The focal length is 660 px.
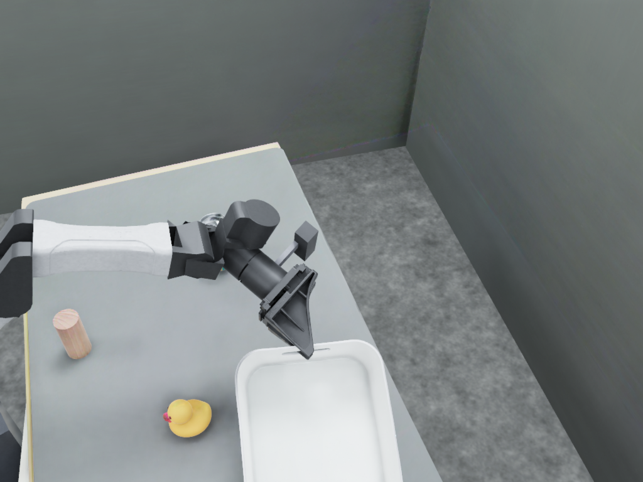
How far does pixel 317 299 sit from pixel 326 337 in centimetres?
9.3

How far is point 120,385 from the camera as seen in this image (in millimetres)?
1159

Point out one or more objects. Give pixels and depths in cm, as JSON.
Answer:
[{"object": "yellow rubber duck", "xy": [186, 425], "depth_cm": 107.3}, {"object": "wooden cylinder", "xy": [70, 318], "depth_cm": 114.3}]

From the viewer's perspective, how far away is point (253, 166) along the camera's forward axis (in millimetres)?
1569

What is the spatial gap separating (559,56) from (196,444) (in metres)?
1.247

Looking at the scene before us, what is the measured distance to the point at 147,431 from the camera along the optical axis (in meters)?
1.099

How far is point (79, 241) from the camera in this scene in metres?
0.879

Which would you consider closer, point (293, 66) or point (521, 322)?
point (521, 322)

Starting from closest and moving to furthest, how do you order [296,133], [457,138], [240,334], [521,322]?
1. [240,334]
2. [521,322]
3. [457,138]
4. [296,133]

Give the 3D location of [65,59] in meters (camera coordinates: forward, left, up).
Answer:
(2.172, 0.846, 0.601)

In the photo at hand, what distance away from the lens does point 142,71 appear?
7.472 feet

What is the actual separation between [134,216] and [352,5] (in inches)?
50.07

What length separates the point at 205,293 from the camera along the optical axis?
4.272 feet

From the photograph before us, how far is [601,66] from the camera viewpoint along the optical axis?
58.20 inches

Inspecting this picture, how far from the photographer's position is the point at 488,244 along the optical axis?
7.275ft

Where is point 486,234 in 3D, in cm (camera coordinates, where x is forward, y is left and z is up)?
(221.7, -55.9, 2.2)

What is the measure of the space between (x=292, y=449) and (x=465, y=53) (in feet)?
5.088

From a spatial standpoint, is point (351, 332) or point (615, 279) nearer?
point (351, 332)
